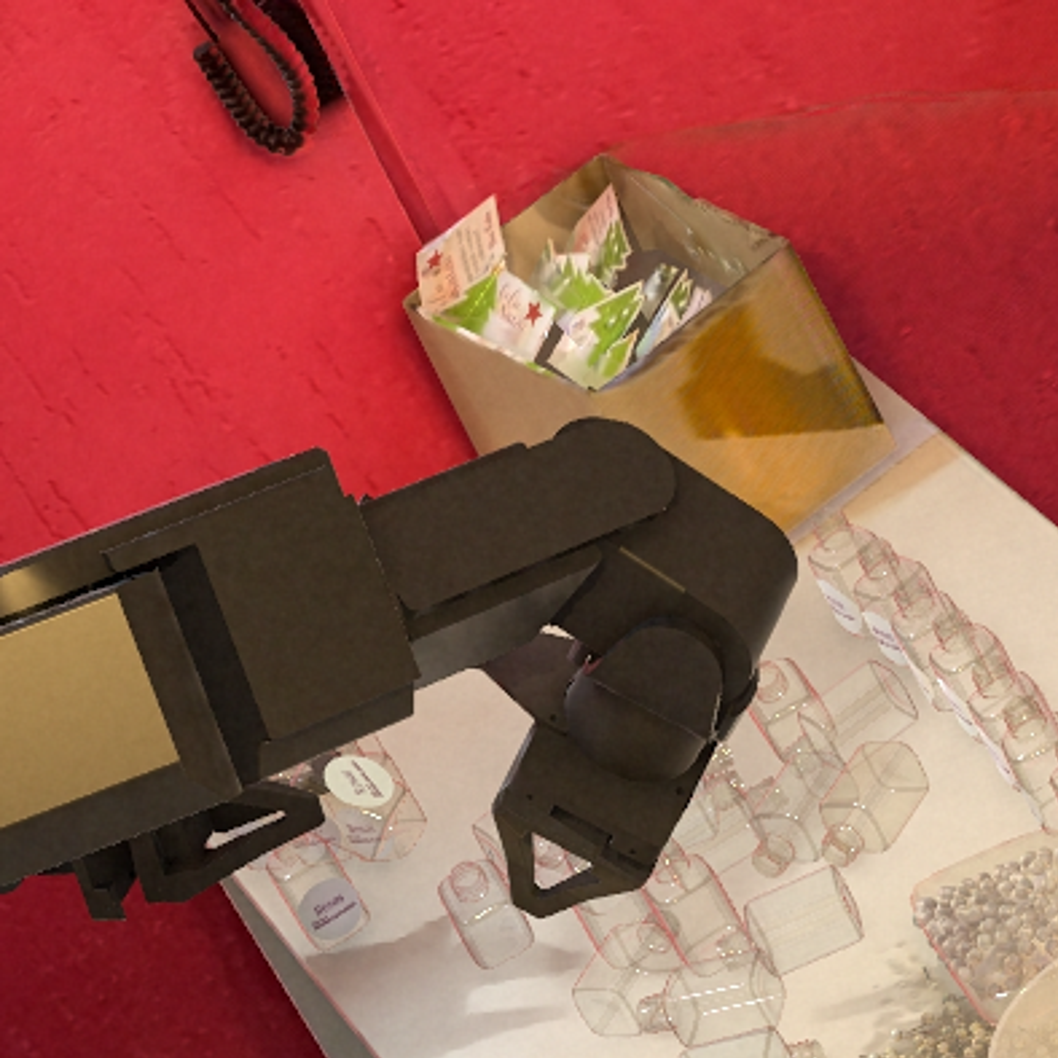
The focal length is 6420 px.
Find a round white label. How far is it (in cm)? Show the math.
Location: (350, 782)
Edge pixels: (325, 769), (391, 792)
Apparent size = √((391 − 325)² + (792 − 769)²) = 70 px
Actual size ≈ 2.9 cm
Depth = focal length × actual size ÷ apparent size = 6420 × 2.9 ÷ 70 = 266.0 cm
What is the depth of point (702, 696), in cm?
244.0
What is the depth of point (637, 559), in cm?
241.5
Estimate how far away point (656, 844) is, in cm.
248.5
